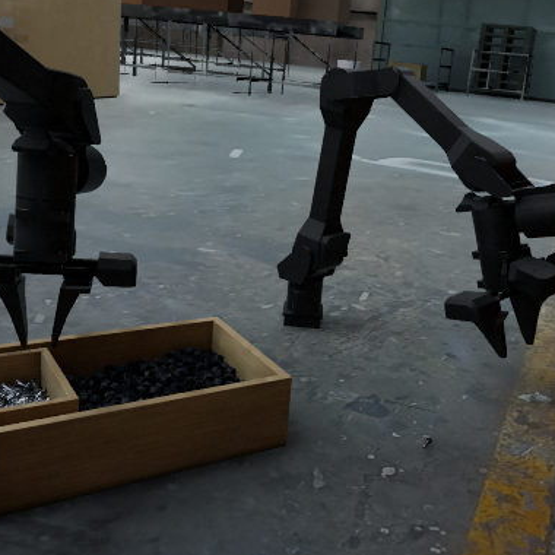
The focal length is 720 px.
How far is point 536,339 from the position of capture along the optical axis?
3.932 feet

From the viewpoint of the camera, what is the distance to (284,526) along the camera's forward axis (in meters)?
0.69

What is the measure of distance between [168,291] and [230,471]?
572 mm

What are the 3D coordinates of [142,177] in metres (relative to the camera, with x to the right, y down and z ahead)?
(-0.420, -0.315, 2.302)

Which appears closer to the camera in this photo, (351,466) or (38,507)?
(38,507)

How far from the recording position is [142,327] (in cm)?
90.4

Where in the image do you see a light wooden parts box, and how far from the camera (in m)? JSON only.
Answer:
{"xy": [104, 452], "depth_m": 0.713}

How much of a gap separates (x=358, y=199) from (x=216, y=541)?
1684 millimetres

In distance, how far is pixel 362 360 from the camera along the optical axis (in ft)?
3.51

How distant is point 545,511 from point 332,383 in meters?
0.34

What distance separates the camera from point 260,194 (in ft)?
7.18

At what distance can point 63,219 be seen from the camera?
0.74 metres

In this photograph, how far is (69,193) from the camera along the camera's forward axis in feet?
2.45

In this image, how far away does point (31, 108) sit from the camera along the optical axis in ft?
2.26

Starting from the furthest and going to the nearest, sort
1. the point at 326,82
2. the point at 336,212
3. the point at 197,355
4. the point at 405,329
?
the point at 405,329
the point at 336,212
the point at 326,82
the point at 197,355

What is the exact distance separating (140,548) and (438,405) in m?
0.45

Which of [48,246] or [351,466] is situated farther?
[351,466]

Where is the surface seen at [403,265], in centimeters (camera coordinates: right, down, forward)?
(27.8, -2.7, 157.4)
